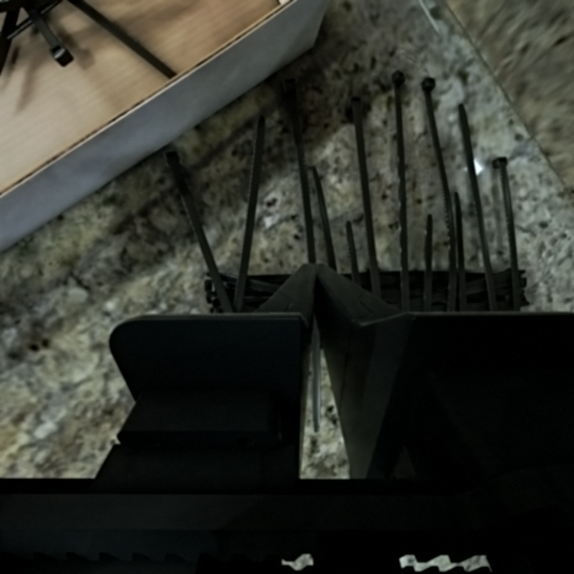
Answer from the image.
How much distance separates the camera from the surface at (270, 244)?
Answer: 15.5 cm
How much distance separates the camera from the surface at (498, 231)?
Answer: 17.9 cm
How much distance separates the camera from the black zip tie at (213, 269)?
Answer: 13.3 cm
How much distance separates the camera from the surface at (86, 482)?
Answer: 4.2 cm
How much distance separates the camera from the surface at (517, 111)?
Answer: 17.6 cm
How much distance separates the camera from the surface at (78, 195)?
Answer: 13.3 cm
